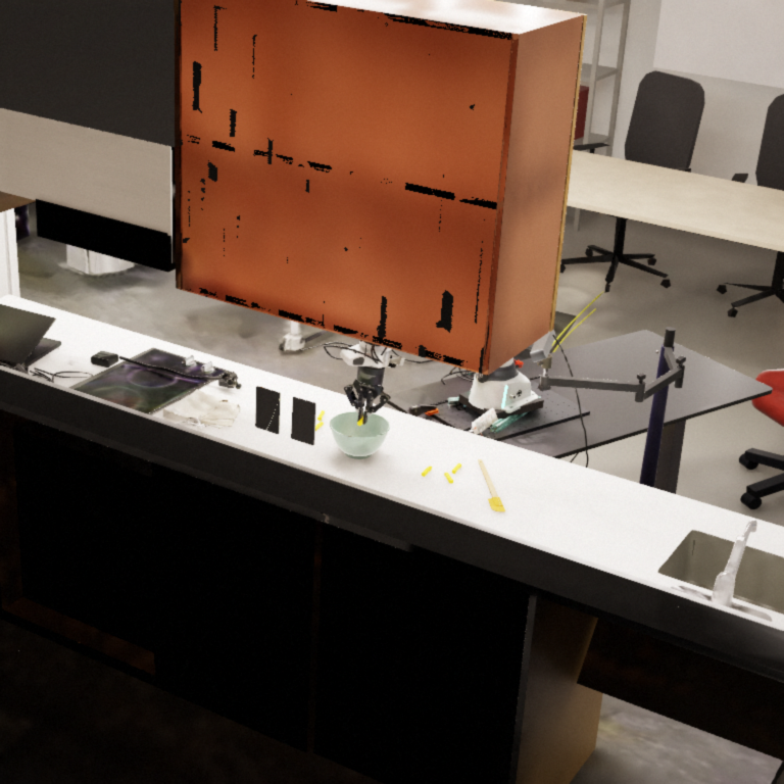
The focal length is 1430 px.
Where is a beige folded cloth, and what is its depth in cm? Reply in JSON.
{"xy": [210, 410], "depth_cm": 409.6}
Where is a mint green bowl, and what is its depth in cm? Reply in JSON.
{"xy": [356, 437], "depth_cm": 382.8}
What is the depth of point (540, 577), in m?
3.344
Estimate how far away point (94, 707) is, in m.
4.235
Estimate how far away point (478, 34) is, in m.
2.977
